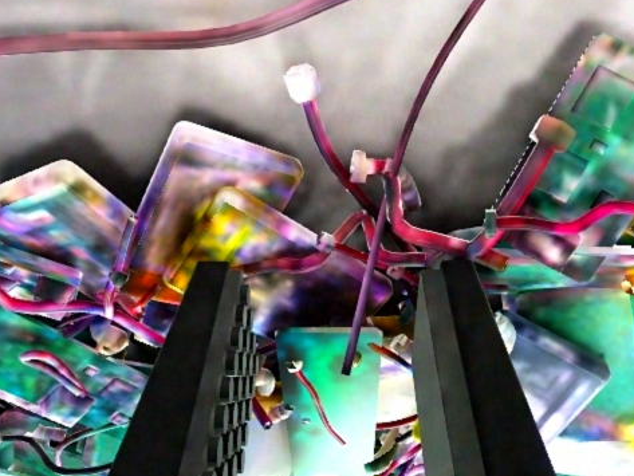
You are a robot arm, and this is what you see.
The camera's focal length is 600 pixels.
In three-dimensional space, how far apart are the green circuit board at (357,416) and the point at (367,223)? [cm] about 3.8 cm
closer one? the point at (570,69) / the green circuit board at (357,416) the point at (570,69)
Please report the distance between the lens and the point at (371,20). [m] about 0.083 m
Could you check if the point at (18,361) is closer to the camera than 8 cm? no
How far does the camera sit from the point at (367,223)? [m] about 0.101 m
